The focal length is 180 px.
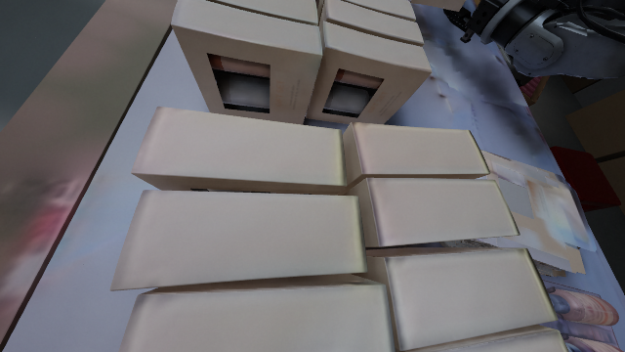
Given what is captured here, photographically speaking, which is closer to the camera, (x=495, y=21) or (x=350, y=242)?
(x=350, y=242)

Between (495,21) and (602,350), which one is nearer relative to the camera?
(602,350)

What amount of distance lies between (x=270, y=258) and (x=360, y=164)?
0.207 ft

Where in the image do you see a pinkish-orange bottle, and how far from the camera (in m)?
[597,311], 0.184 m

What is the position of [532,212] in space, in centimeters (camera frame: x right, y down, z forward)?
(27.0, 4.5, 22.5)

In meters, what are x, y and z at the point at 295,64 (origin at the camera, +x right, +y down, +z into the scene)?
(-0.014, -0.090, 0.147)

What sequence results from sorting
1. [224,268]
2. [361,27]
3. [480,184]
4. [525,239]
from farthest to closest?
[525,239] → [361,27] → [480,184] → [224,268]

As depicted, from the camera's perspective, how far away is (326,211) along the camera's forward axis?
8.4cm

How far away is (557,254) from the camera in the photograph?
21.0 centimetres

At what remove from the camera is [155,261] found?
0.063 m

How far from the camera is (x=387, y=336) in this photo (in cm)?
7.1

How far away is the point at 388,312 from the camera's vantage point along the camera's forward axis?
0.245 feet

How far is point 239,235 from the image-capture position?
7.2 cm

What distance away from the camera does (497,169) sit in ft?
0.783

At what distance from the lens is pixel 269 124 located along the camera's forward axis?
9.5 centimetres

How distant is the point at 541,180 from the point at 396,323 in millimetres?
334

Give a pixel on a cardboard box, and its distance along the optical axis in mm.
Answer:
(491, 291), 89 mm

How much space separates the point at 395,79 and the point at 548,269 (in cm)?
28.8
